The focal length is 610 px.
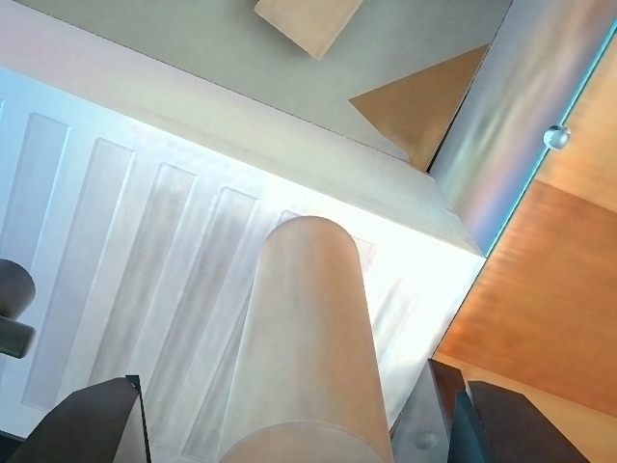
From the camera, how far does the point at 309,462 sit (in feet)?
0.295

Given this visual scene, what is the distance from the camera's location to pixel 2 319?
0.520 ft

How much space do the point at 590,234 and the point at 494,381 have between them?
5.4cm

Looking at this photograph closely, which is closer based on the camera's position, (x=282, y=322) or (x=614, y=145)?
(x=282, y=322)

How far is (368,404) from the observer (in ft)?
0.323

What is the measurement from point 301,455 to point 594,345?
0.426 feet

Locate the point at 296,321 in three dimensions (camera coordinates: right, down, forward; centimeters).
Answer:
(-0.2, 1.7, 11.5)

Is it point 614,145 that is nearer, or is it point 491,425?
point 491,425

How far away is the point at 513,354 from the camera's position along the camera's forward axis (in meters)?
0.186

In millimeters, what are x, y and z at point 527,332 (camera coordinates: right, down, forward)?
(66, 31, 183)

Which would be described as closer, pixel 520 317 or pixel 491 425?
pixel 491 425

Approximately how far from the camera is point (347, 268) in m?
0.145

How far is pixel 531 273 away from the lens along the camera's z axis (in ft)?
0.578

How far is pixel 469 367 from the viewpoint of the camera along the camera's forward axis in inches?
7.40

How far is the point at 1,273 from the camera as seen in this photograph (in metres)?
0.169

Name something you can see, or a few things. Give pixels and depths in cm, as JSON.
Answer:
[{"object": "tall wooden cylinder", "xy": [315, 281], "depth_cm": 13.1}]

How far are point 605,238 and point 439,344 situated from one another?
57 mm

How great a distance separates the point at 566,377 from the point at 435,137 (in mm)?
111
